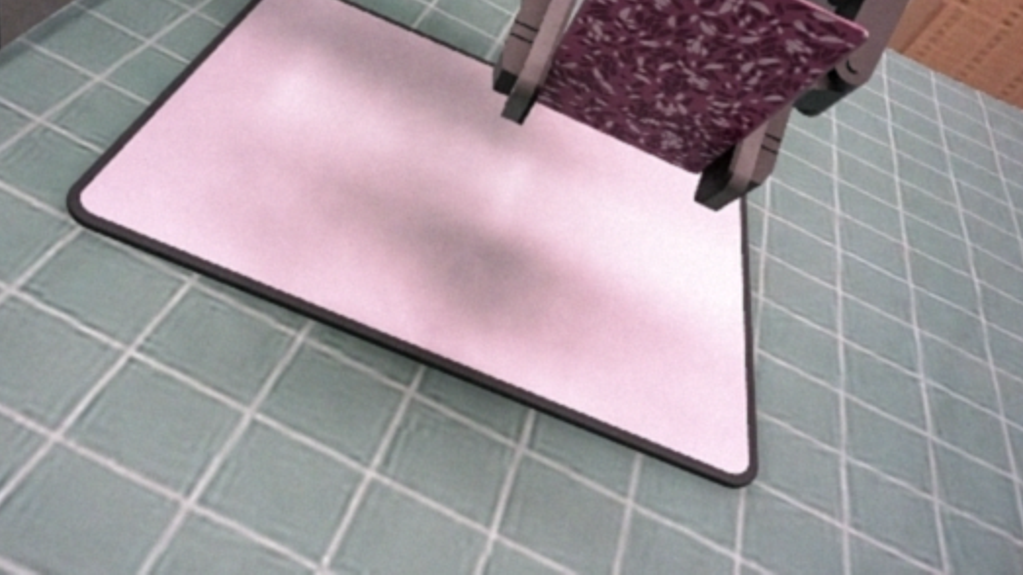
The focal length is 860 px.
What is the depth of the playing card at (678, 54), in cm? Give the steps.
Real span ≈ 5.7 cm
Opposite edges: (579, 7), (785, 105)
Span in the image = √((785 − 579)² + (105 − 7)²) = 228 px
Depth = focal length × real span / span in the image = 860 × 5.7 / 228 = 21.5 cm
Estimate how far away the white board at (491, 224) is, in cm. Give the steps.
Real span ≈ 30.2 cm
Opposite edges: (162, 91), (752, 330)
Span in the image = √((752 − 162)² + (330 − 91)²) = 637 px
Depth = focal length × real span / span in the image = 860 × 30.2 / 637 = 40.8 cm
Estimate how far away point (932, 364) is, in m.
0.458
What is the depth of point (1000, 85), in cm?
102.9
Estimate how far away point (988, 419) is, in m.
0.443
